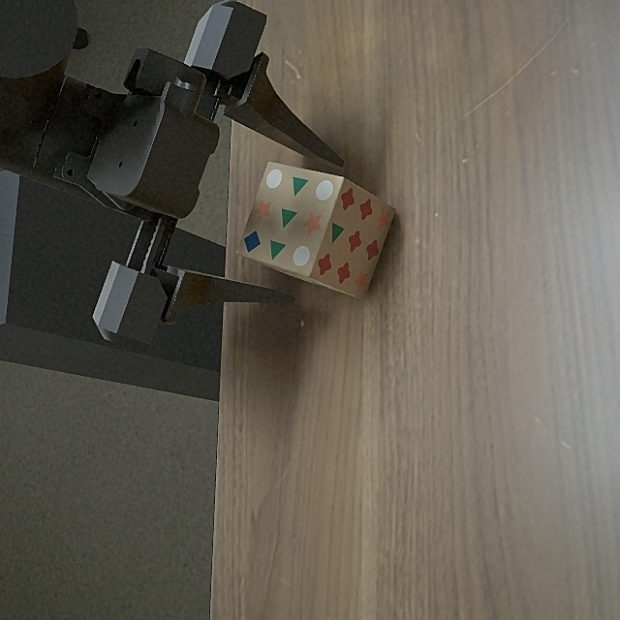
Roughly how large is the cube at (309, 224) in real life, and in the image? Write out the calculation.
Real size ≈ 7.8 cm
Edges: (253, 204), (381, 249)
Apparent size = √((381 - 253)² + (249 - 204)²) = 136 px
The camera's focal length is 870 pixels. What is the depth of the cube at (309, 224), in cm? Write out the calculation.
Depth = focal length × real size / apparent size = 870 × 7.8 / 136 = 49.9 cm
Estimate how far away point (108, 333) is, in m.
0.447
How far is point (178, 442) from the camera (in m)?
1.754
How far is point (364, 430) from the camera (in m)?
0.492
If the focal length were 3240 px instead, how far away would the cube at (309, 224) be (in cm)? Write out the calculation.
Depth = focal length × real size / apparent size = 3240 × 7.8 / 136 = 185.8 cm
